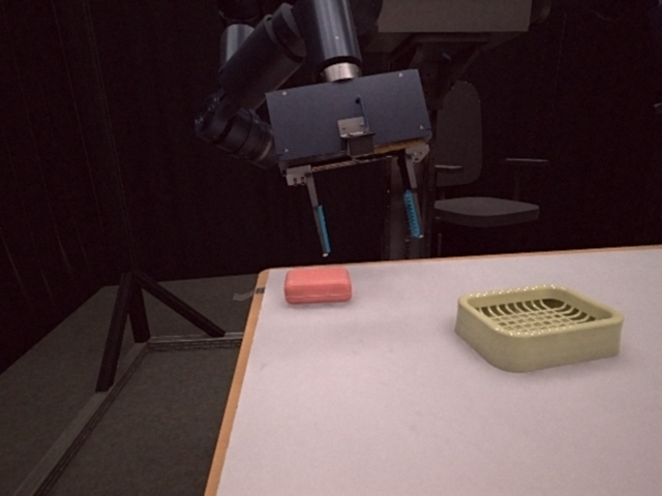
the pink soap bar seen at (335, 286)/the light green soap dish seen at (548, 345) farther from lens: the pink soap bar
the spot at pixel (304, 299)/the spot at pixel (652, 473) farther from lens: the spot at pixel (304, 299)
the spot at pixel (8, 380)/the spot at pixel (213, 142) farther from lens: the spot at pixel (8, 380)
